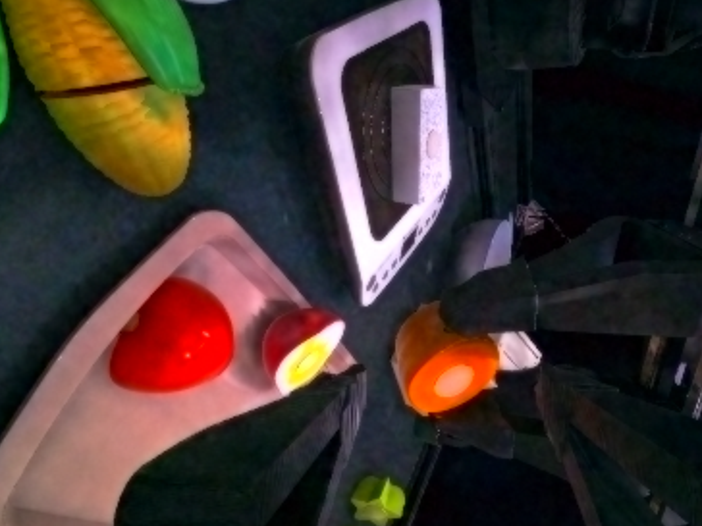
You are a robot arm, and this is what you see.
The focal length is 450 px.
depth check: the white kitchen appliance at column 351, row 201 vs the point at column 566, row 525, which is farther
The point at column 566, row 525

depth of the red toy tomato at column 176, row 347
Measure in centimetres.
Approx. 20.0 centimeters

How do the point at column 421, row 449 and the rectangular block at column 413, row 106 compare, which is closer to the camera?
The rectangular block at column 413, row 106

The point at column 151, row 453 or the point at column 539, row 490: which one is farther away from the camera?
The point at column 539, row 490

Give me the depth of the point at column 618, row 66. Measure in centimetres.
Approx. 55.5 centimeters

